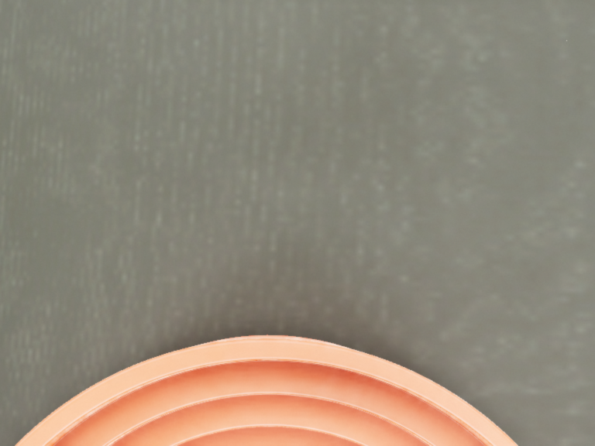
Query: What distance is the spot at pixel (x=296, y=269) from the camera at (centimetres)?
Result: Around 17.8 centimetres.
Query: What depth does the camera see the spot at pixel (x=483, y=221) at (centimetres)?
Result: 18.0 centimetres.
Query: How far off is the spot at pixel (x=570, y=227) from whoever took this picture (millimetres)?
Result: Approximately 180 millimetres.
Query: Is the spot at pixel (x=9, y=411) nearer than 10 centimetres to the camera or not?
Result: no
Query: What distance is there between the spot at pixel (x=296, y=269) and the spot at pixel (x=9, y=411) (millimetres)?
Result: Close to 60 millimetres.
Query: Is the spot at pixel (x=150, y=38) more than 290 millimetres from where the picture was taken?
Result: no
